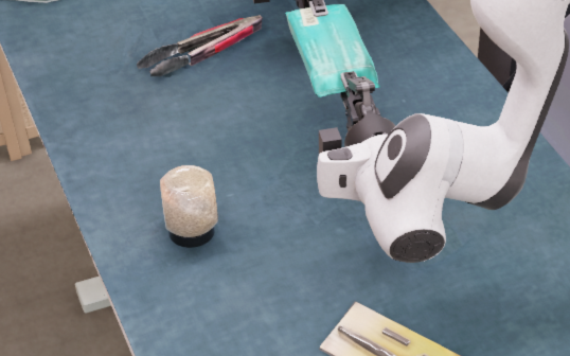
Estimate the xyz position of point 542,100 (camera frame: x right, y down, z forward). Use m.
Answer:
(0.309, -0.093, 1.587)

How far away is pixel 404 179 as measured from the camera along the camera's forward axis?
1604 mm

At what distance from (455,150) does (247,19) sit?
2.400 ft

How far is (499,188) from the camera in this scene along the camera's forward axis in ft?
5.355

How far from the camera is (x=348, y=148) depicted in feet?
5.647

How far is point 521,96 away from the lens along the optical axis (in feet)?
5.251

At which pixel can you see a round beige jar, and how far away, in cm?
[197,201], 179.8 cm

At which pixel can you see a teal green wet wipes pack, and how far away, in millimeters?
[335, 40], 1924 millimeters

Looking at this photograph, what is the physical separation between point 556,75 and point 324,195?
353mm

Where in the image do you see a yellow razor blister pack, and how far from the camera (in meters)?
[368,339], 1.699 meters

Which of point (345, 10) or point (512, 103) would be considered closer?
point (512, 103)

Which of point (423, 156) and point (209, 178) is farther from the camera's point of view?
point (209, 178)

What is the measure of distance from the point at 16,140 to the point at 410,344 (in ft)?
5.457

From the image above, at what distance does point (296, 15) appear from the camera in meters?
1.975

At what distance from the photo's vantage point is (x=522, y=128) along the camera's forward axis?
161.0cm

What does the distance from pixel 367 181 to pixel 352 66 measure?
0.254 meters

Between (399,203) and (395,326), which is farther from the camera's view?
(395,326)

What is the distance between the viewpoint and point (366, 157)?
5.586ft

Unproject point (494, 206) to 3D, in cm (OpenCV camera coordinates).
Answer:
(26.2, 3.5, 165.6)

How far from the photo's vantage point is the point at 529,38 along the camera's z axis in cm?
150.4
